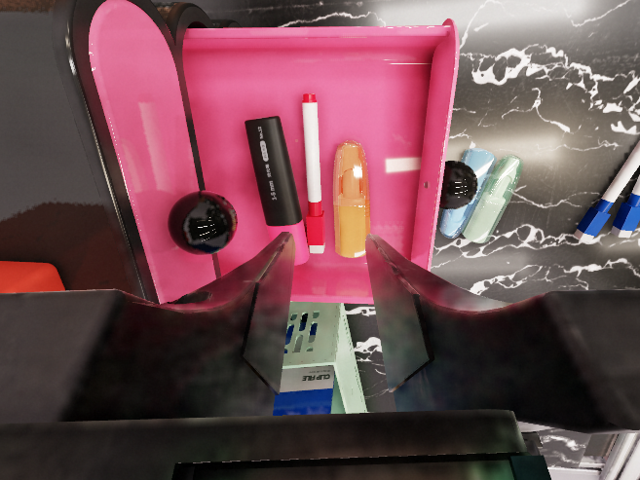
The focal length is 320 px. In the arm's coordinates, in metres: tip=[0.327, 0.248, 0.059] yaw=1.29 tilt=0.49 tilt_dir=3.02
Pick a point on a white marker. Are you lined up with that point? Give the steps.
White marker: pixel (312, 162)
Spot straight below the gripper: (337, 178)
Error right in the image ≈ -0.018 m
Error up in the image ≈ 0.011 m
Image right, in the arm's axes = (cos(yaw), sin(yaw)) = (cos(1.29), sin(1.29)) = (0.277, 0.961)
Image up, in the arm's axes = (-sin(yaw), cos(yaw)) = (-0.961, 0.277)
Move = error right × image right + error up × image up = -0.018 × (0.277, 0.961) + 0.011 × (-0.961, 0.277) = (-0.016, -0.014) m
Goal = tip + move = (0.327, 0.248) + (-0.016, -0.014) = (0.311, 0.234) m
Distance to move = √((-0.016)² + (-0.014)²) = 0.021 m
Lined up (within 0.02 m)? 0.021 ≥ 0.02, so no
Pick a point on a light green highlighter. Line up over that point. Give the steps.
Light green highlighter: pixel (487, 211)
Spot straight below the gripper: (337, 178)
Error right in the image ≈ 0.132 m
Error up in the image ≈ -0.054 m
Image right, in the arm's axes = (cos(yaw), sin(yaw)) = (cos(1.29), sin(1.29)) = (0.277, 0.961)
Image up, in the arm's axes = (-sin(yaw), cos(yaw)) = (-0.961, 0.277)
Move = error right × image right + error up × image up = 0.132 × (0.277, 0.961) + (-0.054) × (-0.961, 0.277) = (0.088, 0.112) m
Goal = tip + move = (0.327, 0.248) + (0.088, 0.112) = (0.415, 0.360) m
Distance to move = √(0.088² + 0.112²) = 0.142 m
Already lined up (within 0.02 m)? 0.142 ≥ 0.02, so no
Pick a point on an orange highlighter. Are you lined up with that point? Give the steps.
Orange highlighter: pixel (347, 222)
Spot straight below the gripper: (337, 178)
Error right in the image ≈ 0.006 m
Error up in the image ≈ -0.033 m
Image right, in the arm's axes = (cos(yaw), sin(yaw)) = (cos(1.29), sin(1.29)) = (0.277, 0.961)
Image up, in the arm's axes = (-sin(yaw), cos(yaw)) = (-0.961, 0.277)
Move = error right × image right + error up × image up = 0.006 × (0.277, 0.961) + (-0.033) × (-0.961, 0.277) = (0.033, -0.003) m
Goal = tip + move = (0.327, 0.248) + (0.033, -0.003) = (0.360, 0.245) m
Distance to move = √(0.033² + (-0.003)²) = 0.033 m
Lined up (within 0.02 m)? 0.033 ≥ 0.02, so no
